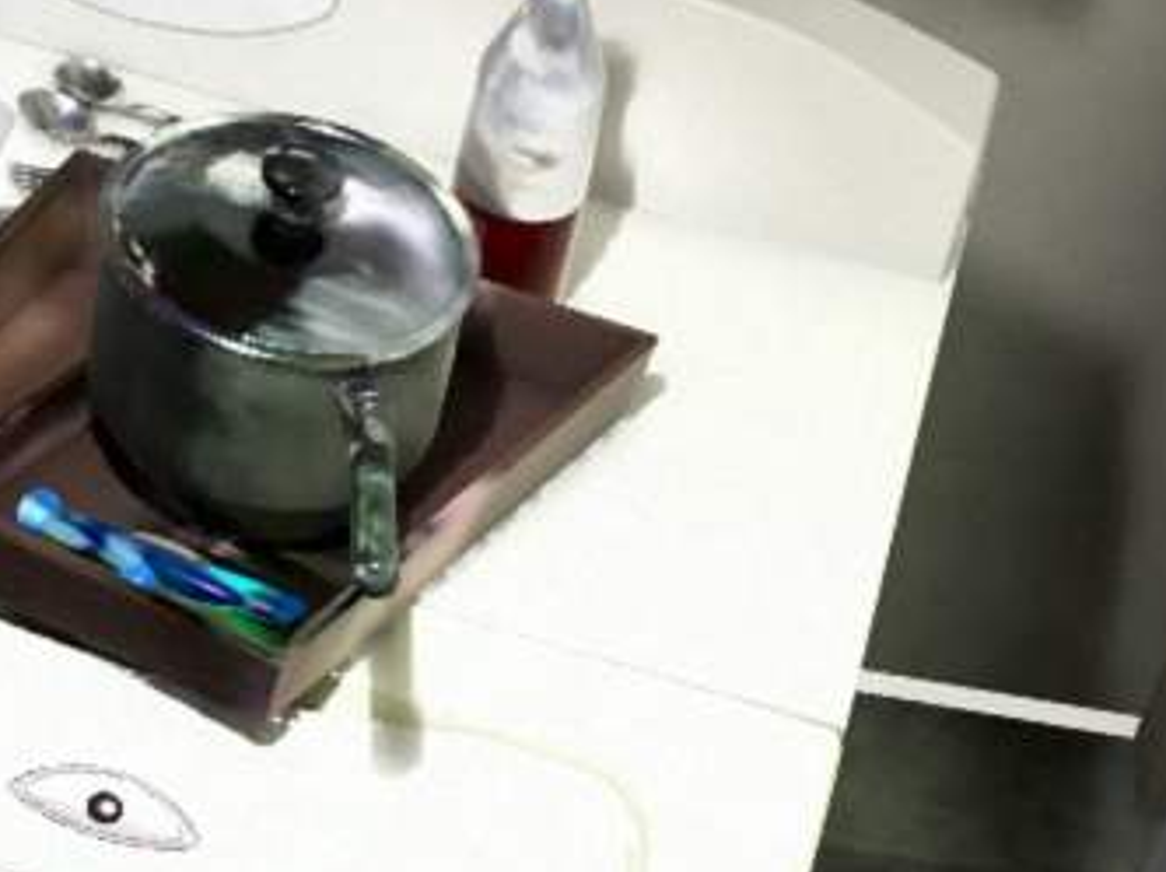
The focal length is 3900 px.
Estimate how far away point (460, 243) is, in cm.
199.8
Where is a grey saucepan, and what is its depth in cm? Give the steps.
Pixel: (187, 418)
Endpoints: (91, 392), (420, 459)
Size in the image = sqrt((420 - 91)**2 + (459 - 392)**2) = 336 px
Actual size ~ 17.3 cm
Distance = focal length * actual size / size in the image = 3900 * 17.3 / 336 = 200.8 cm
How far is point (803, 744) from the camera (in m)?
1.982
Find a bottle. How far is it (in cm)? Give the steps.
Pixel: (551, 50)
Endpoints: (473, 90), (601, 118)
Size in the image = sqrt((601 - 473)**2 + (118 - 90)**2) = 131 px
Actual size ~ 7.1 cm
Distance = focal length * actual size / size in the image = 3900 * 7.1 / 131 = 211.4 cm
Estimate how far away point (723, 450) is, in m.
2.135
